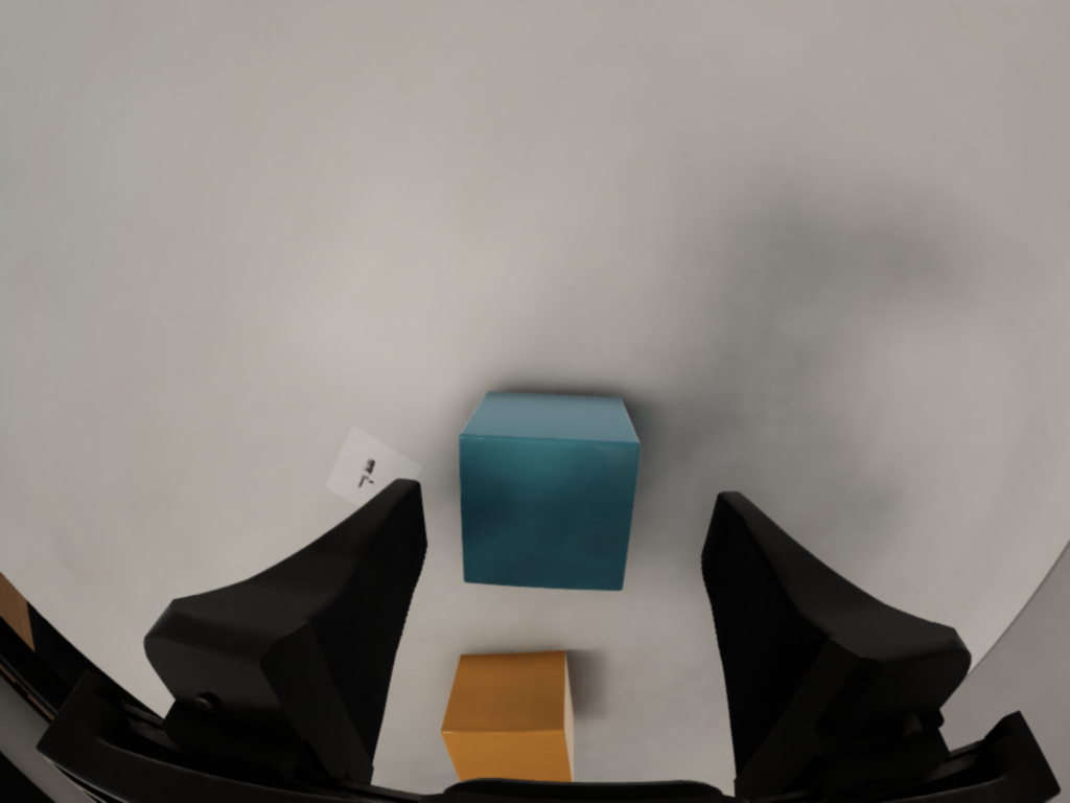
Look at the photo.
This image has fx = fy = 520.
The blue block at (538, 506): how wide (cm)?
4.0
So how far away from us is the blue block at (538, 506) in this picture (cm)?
11.8
